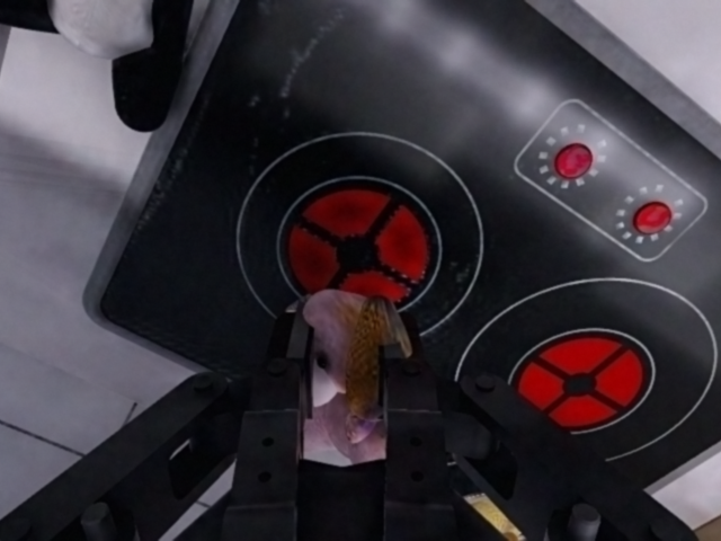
### So how far away from us is the point at column 119, row 108 in this picture, in cm?
14.8 centimeters.

### Determine whether the point at column 348, row 478 or the point at column 489, row 81 is closer to the camera.
The point at column 348, row 478.

### Which has the lower depth value, the point at column 395, row 471 or the point at column 213, row 63?
The point at column 395, row 471.

### Which of these two is further from the camera: the point at column 543, row 308, the point at column 712, row 497?
The point at column 712, row 497.

